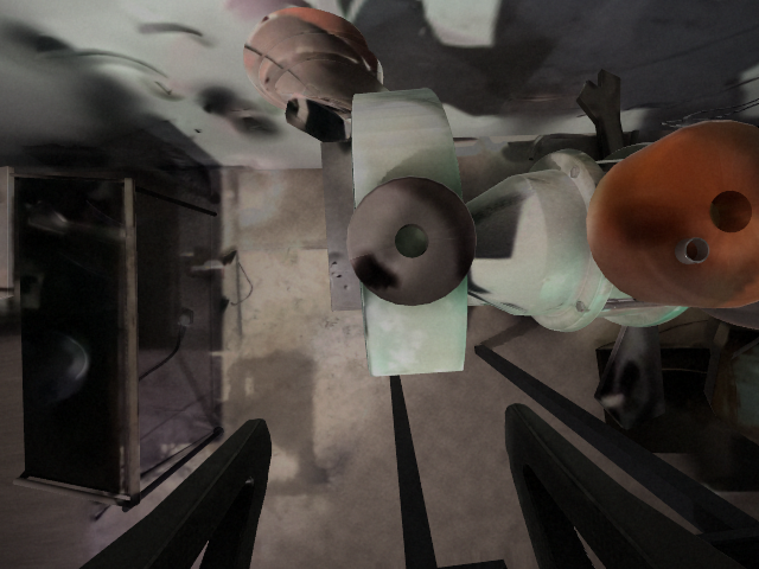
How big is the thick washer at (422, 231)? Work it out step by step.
Actual size ~ 5.3 cm
Endpoints: (360, 281), (462, 200)
Apparent size = sqrt((462 - 360)**2 + (281 - 200)**2) = 130 px
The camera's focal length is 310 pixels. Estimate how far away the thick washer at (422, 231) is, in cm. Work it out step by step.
Depth = focal length * actual size / apparent size = 310 * 5.3 / 130 = 12.6 cm
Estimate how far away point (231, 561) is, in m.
0.07
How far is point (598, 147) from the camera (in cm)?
38.3
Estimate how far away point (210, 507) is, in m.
0.07
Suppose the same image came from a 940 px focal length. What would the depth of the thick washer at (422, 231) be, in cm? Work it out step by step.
Depth = focal length * actual size / apparent size = 940 * 5.3 / 130 = 38.3 cm
